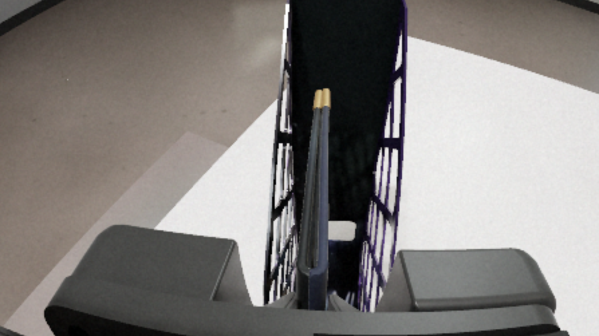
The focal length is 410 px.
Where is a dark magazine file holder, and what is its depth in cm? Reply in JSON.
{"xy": [324, 39], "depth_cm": 27.3}
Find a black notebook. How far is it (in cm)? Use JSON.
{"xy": [316, 174], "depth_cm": 18.8}
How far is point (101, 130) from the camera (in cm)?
168.7
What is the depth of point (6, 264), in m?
1.086
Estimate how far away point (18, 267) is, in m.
1.090
